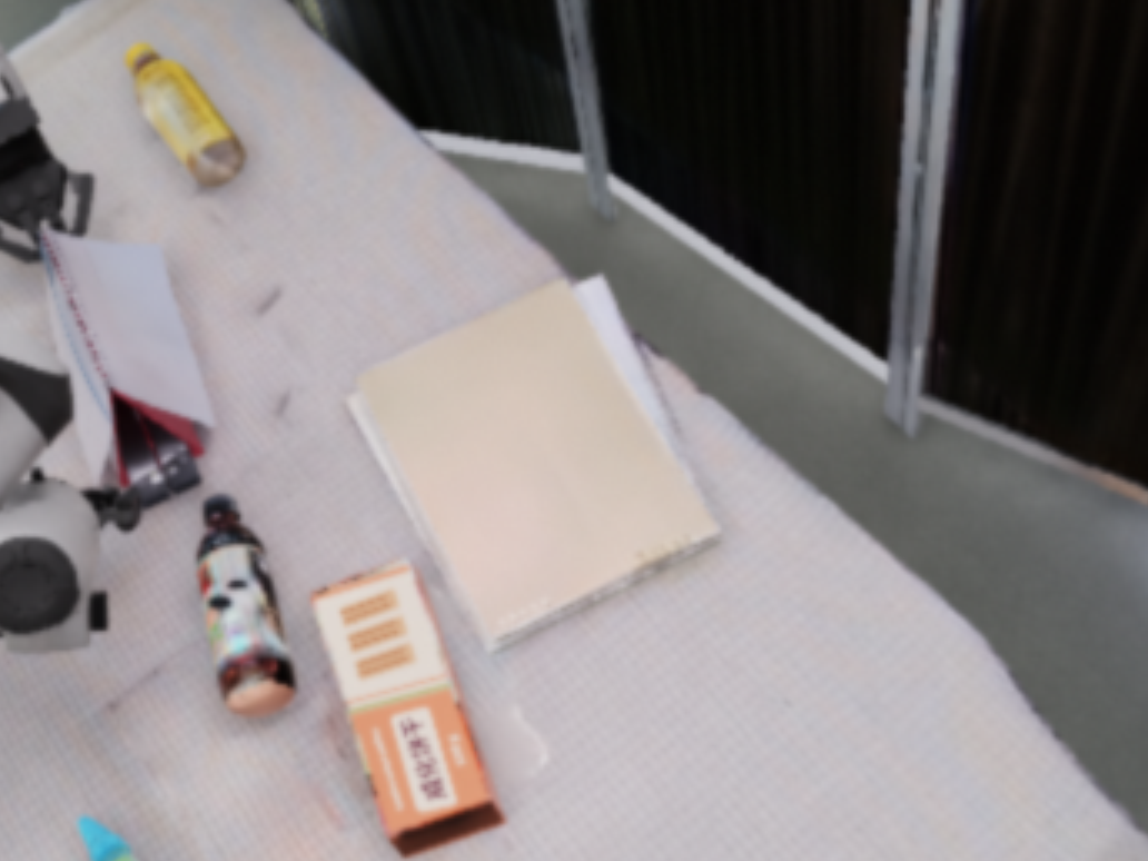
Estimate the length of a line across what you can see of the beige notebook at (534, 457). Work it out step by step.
Physical span ≈ 20.5 cm
Endpoints: (424, 516), (640, 401)
Span in the image = sqrt((640 - 424)^2 + (516 - 401)^2) = 245 px
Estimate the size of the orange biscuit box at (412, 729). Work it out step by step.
Physical span ≈ 23.3 cm
Endpoints: (361, 574), (451, 844)
Span in the image = sqrt((451 - 361)^2 + (844 - 574)^2) = 285 px
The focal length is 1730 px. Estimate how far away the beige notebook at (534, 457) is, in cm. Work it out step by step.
Depth = focal length * physical span / span in the image = 1730 * 20.5 / 245 = 144.8 cm
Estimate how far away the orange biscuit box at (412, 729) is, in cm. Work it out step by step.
Depth = focal length * physical span / span in the image = 1730 * 23.3 / 285 = 141.4 cm
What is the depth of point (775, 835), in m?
1.262
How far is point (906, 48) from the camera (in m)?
1.678
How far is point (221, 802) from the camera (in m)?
1.381
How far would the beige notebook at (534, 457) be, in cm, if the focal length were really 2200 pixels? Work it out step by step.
Depth = focal length * physical span / span in the image = 2200 * 20.5 / 245 = 184.1 cm
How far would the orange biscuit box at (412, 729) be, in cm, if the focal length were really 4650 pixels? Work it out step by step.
Depth = focal length * physical span / span in the image = 4650 * 23.3 / 285 = 380.2 cm
